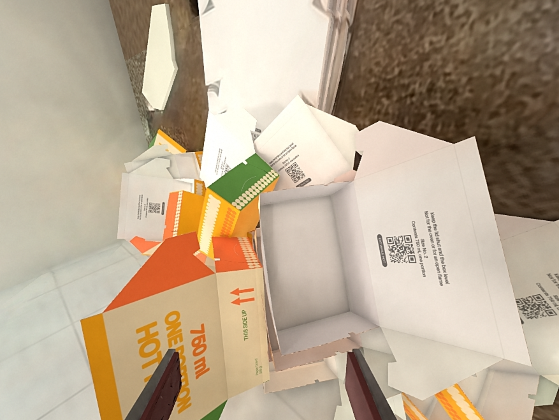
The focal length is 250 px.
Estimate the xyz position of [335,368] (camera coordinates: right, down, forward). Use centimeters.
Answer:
(8.5, 24.6, 39.0)

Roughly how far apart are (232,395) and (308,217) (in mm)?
243

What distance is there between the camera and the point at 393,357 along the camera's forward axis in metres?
0.28

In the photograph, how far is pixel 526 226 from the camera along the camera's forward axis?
11.13 inches

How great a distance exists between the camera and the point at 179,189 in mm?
697

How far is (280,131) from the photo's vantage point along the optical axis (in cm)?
37.0

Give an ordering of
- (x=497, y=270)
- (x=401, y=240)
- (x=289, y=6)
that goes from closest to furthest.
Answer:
(x=497, y=270)
(x=401, y=240)
(x=289, y=6)

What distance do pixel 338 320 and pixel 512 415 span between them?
8.59 inches

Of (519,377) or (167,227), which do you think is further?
(167,227)

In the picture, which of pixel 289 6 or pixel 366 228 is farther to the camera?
pixel 289 6

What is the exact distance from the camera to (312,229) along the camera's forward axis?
336 mm

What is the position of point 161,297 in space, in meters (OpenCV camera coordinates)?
(-0.116, 0.086, 0.240)

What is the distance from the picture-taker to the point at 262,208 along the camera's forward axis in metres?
0.32

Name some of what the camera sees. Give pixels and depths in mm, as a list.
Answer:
- off-white slab (162,82): 683 mm
- open meal box (334,243): 340 mm

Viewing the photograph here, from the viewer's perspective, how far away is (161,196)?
670mm

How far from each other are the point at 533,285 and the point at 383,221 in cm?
19.4

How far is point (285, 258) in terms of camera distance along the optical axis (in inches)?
12.62

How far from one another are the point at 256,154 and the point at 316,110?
0.13 m
